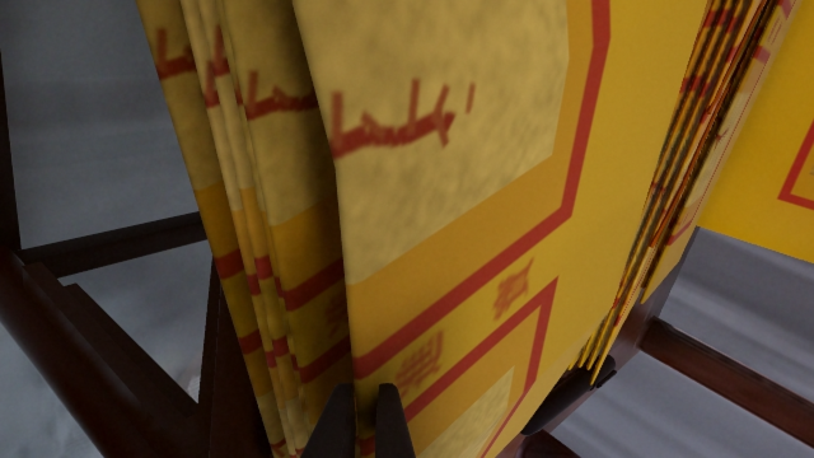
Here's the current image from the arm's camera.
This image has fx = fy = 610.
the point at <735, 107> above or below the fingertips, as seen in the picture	above
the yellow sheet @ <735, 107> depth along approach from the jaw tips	228 millimeters
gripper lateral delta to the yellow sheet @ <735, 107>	190 millimeters to the right
